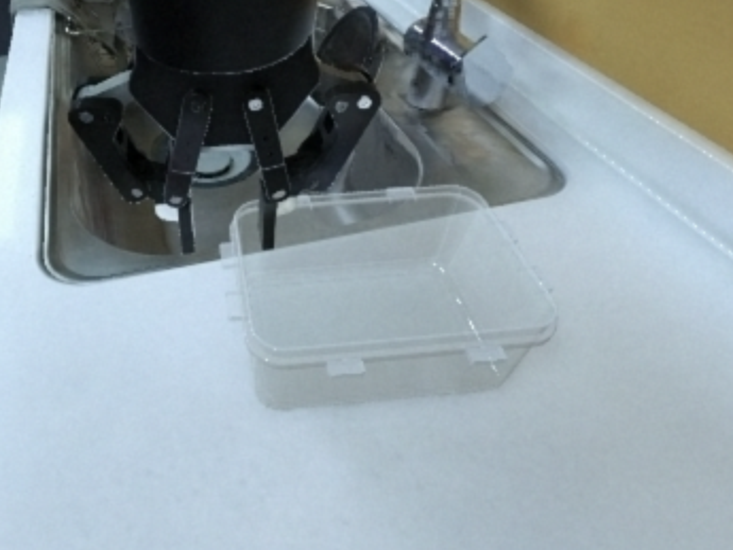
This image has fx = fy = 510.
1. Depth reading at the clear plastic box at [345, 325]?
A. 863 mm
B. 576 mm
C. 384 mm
C
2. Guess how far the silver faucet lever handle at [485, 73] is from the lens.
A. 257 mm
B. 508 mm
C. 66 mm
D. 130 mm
B
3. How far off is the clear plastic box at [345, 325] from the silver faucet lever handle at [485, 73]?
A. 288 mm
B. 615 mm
A
